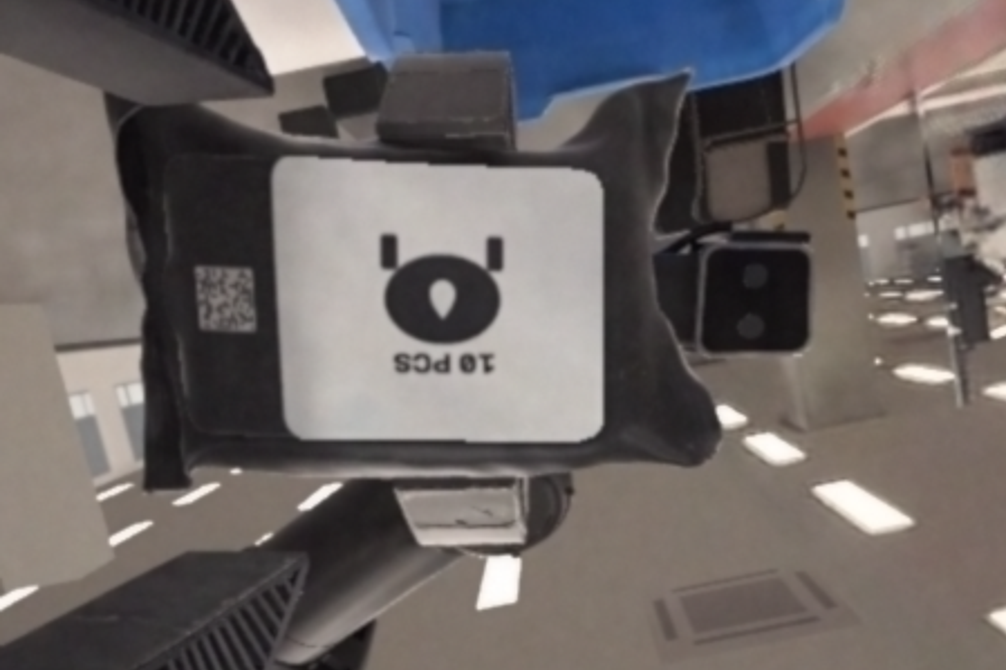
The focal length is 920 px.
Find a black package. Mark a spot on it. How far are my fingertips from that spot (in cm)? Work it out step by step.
Where the fingertips would meet: at (269, 331), depth ≈ 19.2 cm
Black package: at (258, 366), depth ≈ 18.1 cm
Ahead = object depth - fingertip depth = 18.1 - 19.2 = -1.1 cm
Right of the fingertips ≈ 0.2 cm
Down from the fingertips ≈ 0.8 cm
Total distance = √(ahead² + right² + down²) = √((-1.1)² + 0.2² + 0.8²) = 1.4 cm
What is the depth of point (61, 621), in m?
0.14
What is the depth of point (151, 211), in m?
0.18
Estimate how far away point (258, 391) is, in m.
0.18
